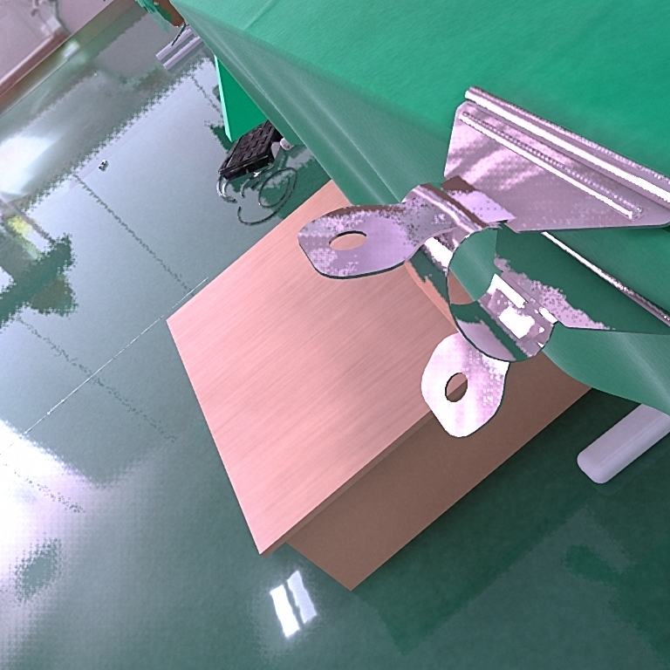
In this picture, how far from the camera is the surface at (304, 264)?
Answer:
Looking through the camera, the surface at (304, 264) is about 1.237 metres away.
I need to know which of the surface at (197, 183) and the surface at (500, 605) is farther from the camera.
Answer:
Depth comparison of the surface at (197, 183) and the surface at (500, 605): the farther is the surface at (197, 183).
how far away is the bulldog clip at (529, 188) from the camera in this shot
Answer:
Looking through the camera, the bulldog clip at (529, 188) is about 0.136 metres away.
